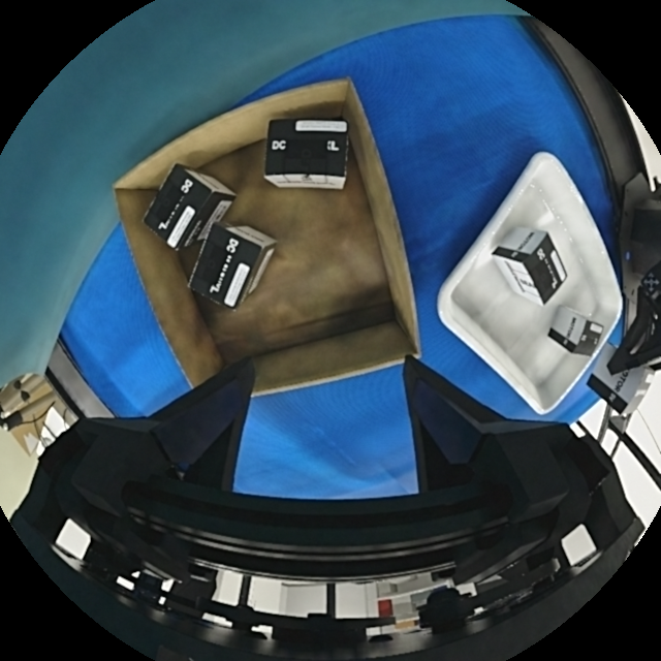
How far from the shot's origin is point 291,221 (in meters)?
0.22

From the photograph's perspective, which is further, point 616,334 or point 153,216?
point 616,334

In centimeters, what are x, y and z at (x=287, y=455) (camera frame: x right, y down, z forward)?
(-6.4, 18.8, 35.2)

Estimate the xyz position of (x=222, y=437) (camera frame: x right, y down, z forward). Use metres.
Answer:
(-0.041, 0.040, 0.086)

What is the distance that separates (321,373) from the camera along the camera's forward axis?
0.21m

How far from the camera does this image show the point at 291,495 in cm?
40.1

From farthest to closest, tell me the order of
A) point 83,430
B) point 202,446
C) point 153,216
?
point 153,216, point 202,446, point 83,430

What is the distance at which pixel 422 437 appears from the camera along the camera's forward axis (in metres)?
0.09

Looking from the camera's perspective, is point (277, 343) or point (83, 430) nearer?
point (83, 430)

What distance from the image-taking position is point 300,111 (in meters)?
0.15

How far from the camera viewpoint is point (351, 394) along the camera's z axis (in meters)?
0.30

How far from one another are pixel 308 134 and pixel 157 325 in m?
0.27

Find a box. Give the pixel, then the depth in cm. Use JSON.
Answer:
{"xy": [577, 341], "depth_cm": 21.0}

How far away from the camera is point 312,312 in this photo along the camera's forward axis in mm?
258

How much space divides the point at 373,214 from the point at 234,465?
217mm

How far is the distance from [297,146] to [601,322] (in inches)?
18.08

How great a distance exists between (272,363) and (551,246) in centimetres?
30.0

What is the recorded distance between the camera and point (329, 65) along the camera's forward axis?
6.15 inches
